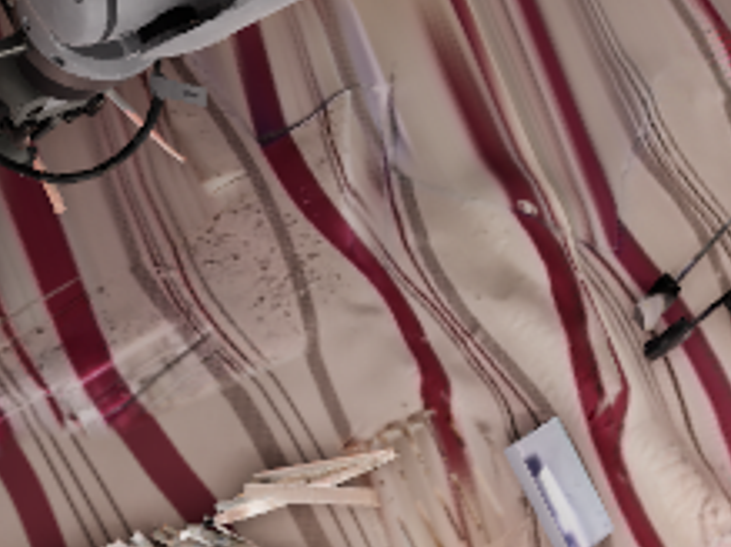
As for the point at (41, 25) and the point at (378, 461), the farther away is the point at (378, 461).
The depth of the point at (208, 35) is 766 mm.
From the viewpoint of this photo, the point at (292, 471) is 1049 mm away.
